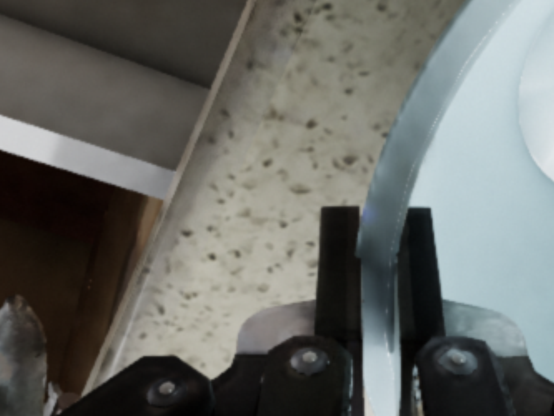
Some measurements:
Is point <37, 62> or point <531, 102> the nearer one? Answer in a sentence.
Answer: It's point <531, 102>.
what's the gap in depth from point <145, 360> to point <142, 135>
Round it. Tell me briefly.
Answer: Estimated 0.18 m.
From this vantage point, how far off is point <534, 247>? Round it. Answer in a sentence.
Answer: It's about 0.22 m away.
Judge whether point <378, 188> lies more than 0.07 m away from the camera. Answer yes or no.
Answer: yes
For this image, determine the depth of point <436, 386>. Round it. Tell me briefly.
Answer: 0.11 m from the camera.
